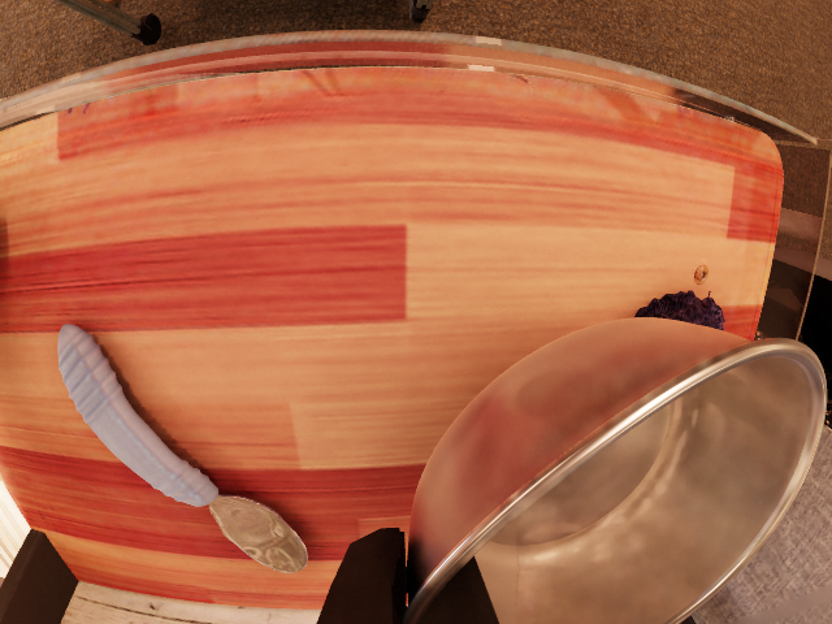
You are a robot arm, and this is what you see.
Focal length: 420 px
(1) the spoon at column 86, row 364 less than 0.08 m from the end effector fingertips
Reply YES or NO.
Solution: NO
